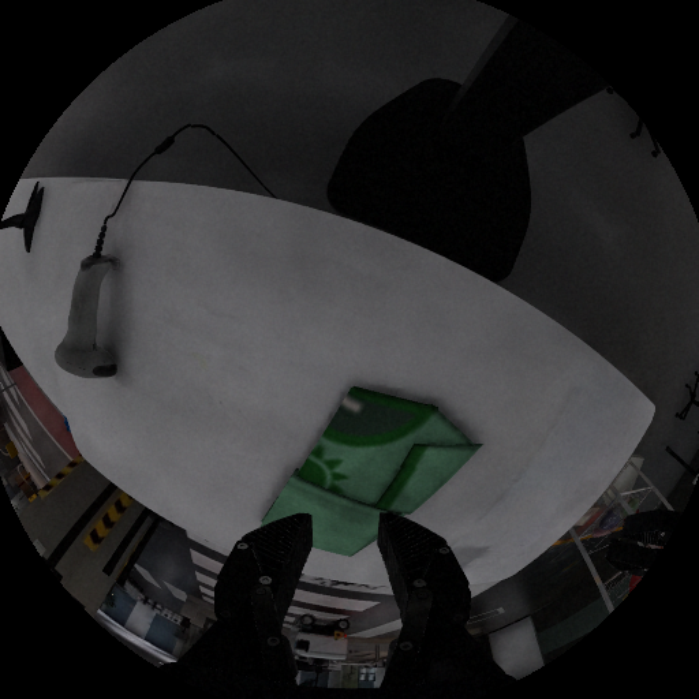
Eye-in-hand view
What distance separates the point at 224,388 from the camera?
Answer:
247 millimeters
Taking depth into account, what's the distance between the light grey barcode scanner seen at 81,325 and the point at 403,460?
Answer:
398 millimeters
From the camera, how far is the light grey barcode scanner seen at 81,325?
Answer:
176 millimeters
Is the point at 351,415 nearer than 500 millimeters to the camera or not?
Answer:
Yes
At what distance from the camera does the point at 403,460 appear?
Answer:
250 millimeters
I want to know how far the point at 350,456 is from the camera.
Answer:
253 millimeters
